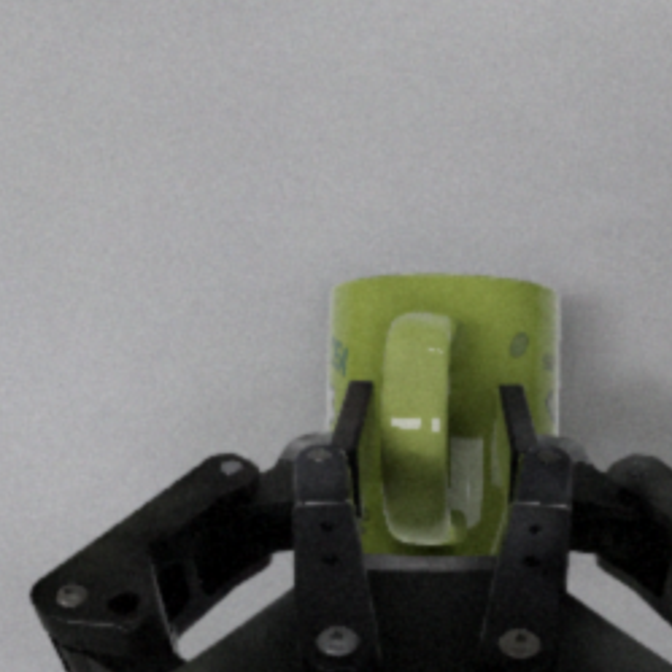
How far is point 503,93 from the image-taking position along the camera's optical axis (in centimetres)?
29.4

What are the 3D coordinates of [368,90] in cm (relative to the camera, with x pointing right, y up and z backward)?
(1.4, 11.9, -30.4)

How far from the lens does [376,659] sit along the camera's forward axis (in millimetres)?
89

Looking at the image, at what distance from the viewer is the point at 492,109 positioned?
0.963ft

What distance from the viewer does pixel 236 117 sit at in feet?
1.03

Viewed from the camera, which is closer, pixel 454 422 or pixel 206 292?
pixel 454 422

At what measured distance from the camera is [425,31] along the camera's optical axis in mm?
304

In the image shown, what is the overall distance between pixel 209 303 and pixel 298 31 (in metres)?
0.15

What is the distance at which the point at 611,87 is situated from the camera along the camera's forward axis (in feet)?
0.94

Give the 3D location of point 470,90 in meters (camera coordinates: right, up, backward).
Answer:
(0.064, 0.118, -0.296)

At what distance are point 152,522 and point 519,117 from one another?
0.25 m

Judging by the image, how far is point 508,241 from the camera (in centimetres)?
28.5

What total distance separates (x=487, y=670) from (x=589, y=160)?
0.26m

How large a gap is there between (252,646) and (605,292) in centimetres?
23.2

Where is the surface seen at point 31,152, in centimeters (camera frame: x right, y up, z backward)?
(-17.1, 9.2, -33.0)

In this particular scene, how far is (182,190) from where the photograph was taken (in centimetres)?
31.2

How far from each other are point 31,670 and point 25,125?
292mm

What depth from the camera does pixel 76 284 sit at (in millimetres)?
315

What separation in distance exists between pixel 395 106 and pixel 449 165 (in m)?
0.04
